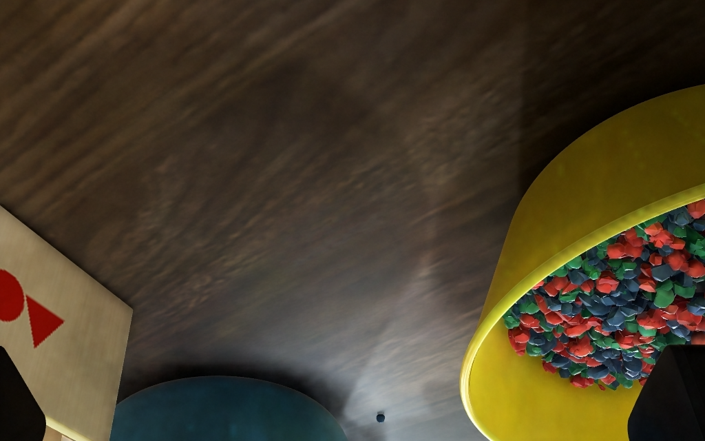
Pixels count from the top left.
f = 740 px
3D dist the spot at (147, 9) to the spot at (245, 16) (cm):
2.7
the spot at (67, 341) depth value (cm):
26.7
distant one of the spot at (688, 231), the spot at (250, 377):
spot at (250, 377)
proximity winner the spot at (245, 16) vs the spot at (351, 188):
spot at (245, 16)
